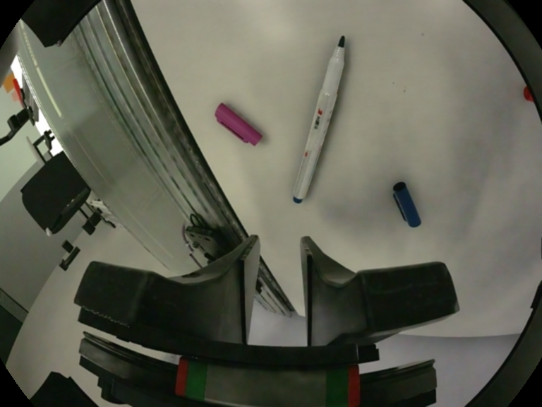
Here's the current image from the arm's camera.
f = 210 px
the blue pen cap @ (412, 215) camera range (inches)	5.5
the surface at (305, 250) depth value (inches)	4.4
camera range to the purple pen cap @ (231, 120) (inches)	5.9
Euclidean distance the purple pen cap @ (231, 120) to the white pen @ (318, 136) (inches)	2.6
